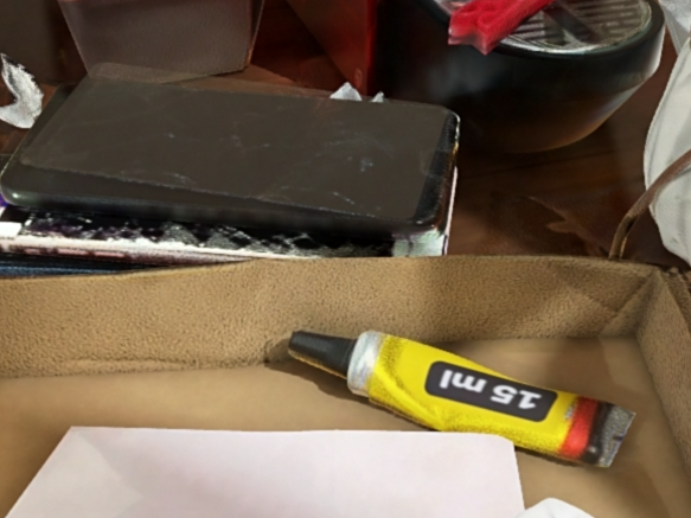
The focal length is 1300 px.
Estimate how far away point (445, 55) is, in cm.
48.8
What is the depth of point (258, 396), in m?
0.387
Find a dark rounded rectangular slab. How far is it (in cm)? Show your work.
Location: (356, 135)
Opposite edges: (56, 110), (431, 163)
Span in pixels = sqrt((431 - 56)^2 + (163 - 110)^2) = 379 px
Actual span ≈ 14.1 cm
Distance = focal length * actual span / span in pixels = 1300 * 14.1 / 379 = 48.4 cm
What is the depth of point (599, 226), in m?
0.471
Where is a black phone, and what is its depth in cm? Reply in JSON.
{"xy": [33, 179], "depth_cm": 44.5}
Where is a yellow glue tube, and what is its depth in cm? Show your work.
Location: (434, 401)
Opposite edges: (309, 348), (619, 446)
Span in pixels = sqrt((619 - 309)^2 + (446 - 348)^2) = 325 px
Actual span ≈ 9.3 cm
Distance = focal length * actual span / span in pixels = 1300 * 9.3 / 325 = 37.2 cm
